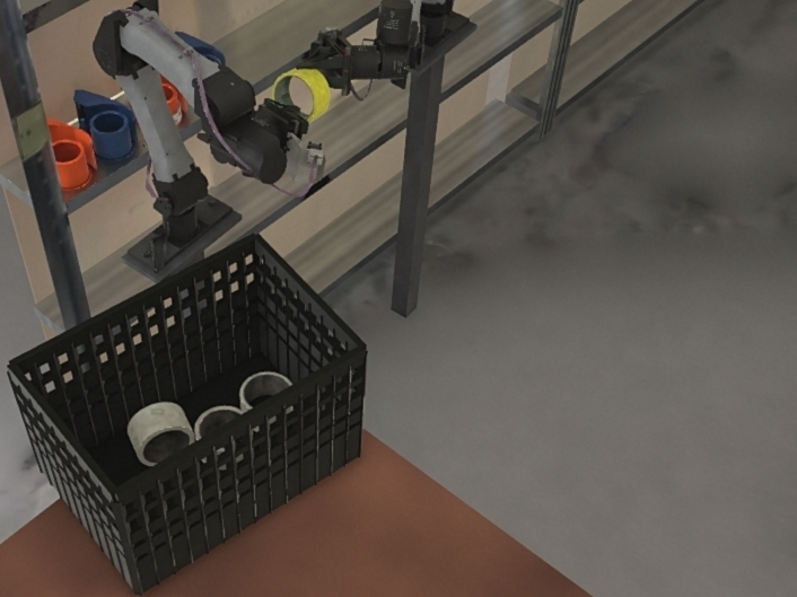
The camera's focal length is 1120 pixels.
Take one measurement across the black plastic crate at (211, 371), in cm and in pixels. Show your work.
Actual size ≈ 50.5 cm
Opposite edges: (56, 490), (336, 313)
Size in the image = √((336 - 56)² + (490 - 313)²) = 331 px
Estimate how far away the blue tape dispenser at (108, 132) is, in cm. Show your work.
Actual size ≈ 13.4 cm
Opposite edges: (101, 95), (114, 161)
Size in the image = √((114 - 101)² + (161 - 95)²) = 67 px
Depth = focal length · actual size / size in the image = 1120 · 13.4 / 67 = 224.0 cm
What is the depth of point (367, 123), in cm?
289.2
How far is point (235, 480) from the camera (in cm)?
163.2
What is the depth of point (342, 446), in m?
1.780
